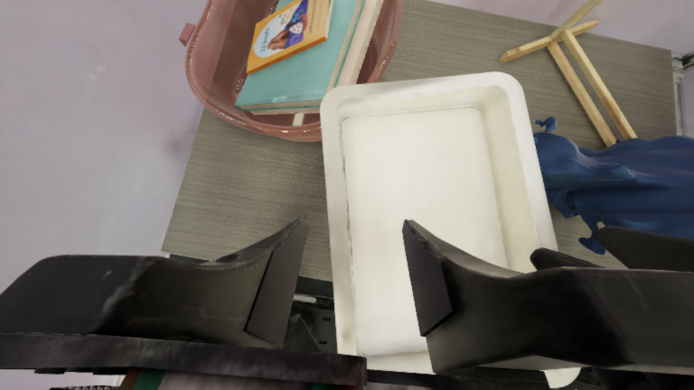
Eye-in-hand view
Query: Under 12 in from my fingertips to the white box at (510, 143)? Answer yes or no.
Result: yes
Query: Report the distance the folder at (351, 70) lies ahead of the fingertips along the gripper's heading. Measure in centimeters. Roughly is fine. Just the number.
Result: 29
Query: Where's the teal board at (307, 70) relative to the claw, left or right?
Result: left
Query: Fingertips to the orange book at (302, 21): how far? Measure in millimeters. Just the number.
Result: 435
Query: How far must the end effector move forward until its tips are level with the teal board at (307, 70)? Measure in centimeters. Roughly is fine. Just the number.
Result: 31
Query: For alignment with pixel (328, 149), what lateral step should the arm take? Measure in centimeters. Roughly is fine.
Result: left 3
